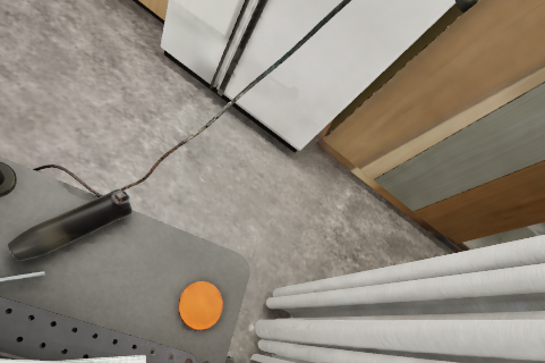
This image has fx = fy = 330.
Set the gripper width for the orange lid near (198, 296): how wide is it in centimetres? Best guess: 6.6 centimetres.
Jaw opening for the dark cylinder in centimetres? Maybe 3.8 centimetres.
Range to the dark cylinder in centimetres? Looks like 41.2 centimetres.
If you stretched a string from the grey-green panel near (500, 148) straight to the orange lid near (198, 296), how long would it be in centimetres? The distance is about 143.9 centimetres.
